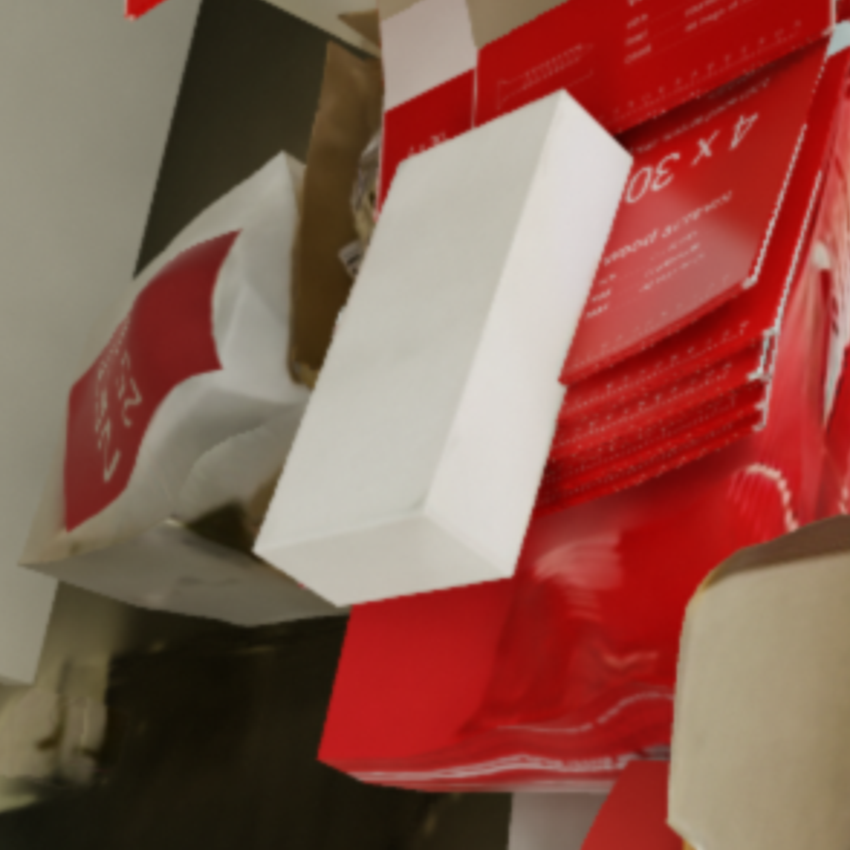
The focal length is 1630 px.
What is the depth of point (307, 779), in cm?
244.9
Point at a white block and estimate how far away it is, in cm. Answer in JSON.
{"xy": [469, 397], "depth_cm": 69.8}
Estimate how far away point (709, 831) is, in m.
0.528
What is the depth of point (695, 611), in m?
0.561
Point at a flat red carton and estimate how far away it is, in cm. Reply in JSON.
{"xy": [663, 261], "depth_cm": 72.4}
